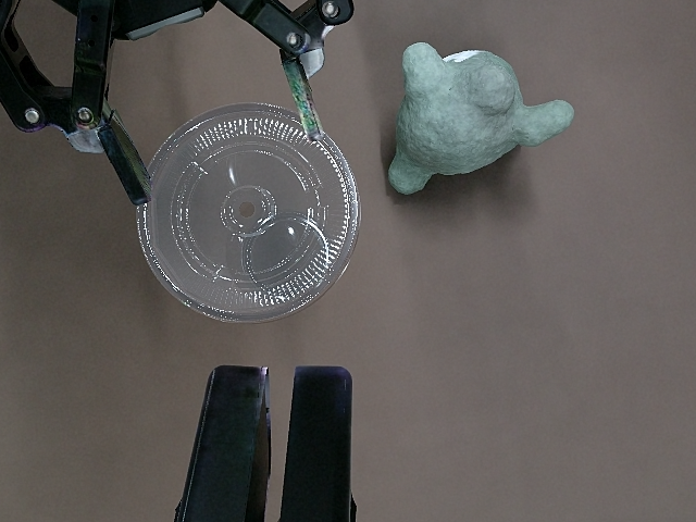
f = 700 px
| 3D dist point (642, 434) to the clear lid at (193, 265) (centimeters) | 29 |
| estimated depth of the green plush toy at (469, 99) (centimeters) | 38 |
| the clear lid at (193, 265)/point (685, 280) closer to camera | clear lid at (193, 265) |
